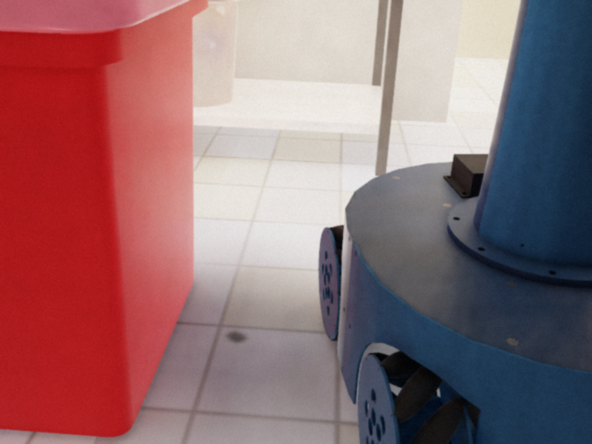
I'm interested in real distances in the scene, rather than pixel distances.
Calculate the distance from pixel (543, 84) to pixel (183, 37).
528 mm
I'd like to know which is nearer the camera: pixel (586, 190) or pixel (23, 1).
Pixel (23, 1)
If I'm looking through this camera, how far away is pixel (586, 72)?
644 mm
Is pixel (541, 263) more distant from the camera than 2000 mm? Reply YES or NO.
NO
